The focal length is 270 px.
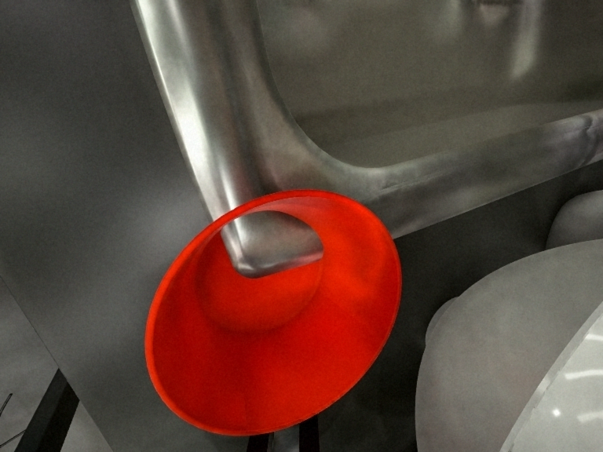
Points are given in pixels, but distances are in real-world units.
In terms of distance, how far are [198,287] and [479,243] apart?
0.167 meters

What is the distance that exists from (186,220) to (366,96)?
0.221 m

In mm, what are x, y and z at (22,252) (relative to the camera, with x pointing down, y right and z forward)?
(8, -82, 80)

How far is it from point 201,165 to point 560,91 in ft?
1.228

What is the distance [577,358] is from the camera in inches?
6.84

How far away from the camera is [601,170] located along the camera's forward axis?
21.2cm

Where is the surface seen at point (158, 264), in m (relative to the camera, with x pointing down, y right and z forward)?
(0.014, -0.051, 0.096)

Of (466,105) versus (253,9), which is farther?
(466,105)

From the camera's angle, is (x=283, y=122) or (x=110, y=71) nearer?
(x=110, y=71)

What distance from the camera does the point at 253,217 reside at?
0.101 m

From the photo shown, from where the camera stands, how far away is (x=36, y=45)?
0.230 ft

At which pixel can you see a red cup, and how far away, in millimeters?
(241, 342), 110 millimeters

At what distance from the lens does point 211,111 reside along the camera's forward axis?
8.6cm

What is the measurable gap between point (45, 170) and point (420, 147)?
0.170m

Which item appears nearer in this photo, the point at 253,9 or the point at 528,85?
the point at 253,9

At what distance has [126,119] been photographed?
3.22 inches

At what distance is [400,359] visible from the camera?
0.554 ft

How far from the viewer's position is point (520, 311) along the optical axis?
9.2 cm
